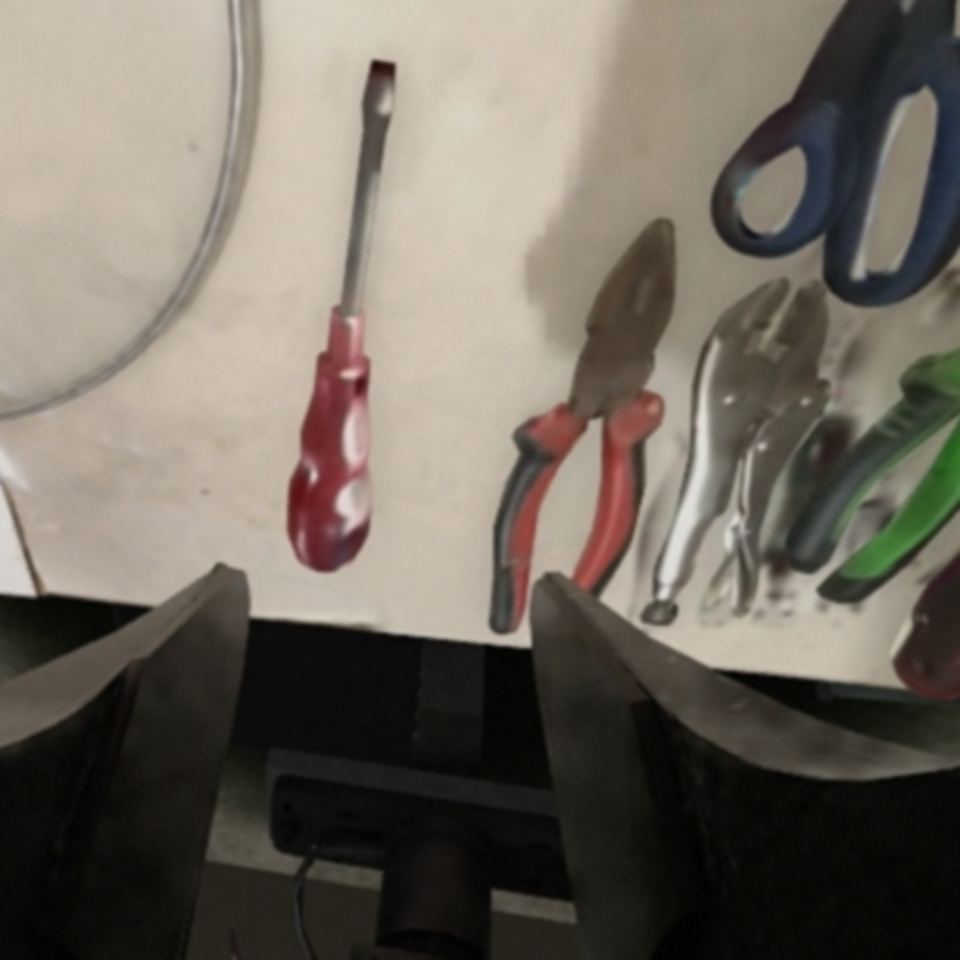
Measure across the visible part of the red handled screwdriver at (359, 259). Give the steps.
Physical size ≈ 19.6 cm
Opposite edges: (321, 571), (384, 61)
Size in pixels = sqrt((384 - 321)^2 + (571 - 61)^2) = 514 px
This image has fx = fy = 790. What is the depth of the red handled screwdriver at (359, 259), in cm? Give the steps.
Distance = focal length * physical size / size in pixels = 790 * 19.6 / 514 = 30.1 cm
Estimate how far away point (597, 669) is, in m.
0.10
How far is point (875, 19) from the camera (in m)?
0.22
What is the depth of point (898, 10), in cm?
22.1
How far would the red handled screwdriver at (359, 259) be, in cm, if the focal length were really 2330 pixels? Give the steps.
Distance = focal length * physical size / size in pixels = 2330 * 19.6 / 514 = 88.8 cm
